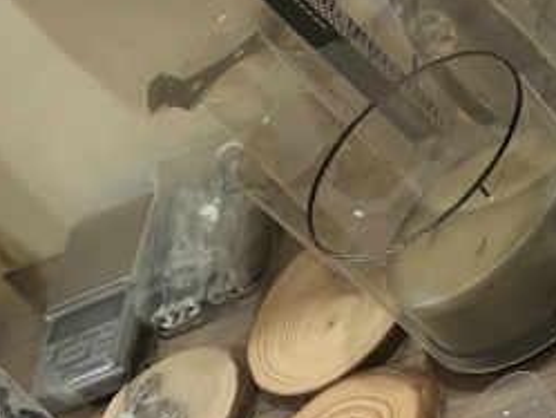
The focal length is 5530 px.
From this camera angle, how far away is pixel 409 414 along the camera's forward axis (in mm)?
2228

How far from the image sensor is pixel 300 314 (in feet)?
7.649

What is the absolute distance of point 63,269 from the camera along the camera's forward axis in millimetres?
2463

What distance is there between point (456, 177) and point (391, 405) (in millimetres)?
99

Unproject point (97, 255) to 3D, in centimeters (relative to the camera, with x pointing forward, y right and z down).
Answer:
(245.1, -8.0, 2.1)

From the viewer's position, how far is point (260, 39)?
2.326m

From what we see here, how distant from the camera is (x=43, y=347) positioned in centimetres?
243.8

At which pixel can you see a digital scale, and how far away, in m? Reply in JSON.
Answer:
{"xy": [97, 264], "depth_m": 2.446}

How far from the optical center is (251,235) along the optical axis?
238.8 cm

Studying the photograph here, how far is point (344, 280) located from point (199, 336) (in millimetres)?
93

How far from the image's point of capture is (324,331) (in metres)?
2.310

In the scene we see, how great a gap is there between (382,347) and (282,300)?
84mm

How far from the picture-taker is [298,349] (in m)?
2.314

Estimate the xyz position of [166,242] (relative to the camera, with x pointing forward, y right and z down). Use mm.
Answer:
(2431, -49, 15)
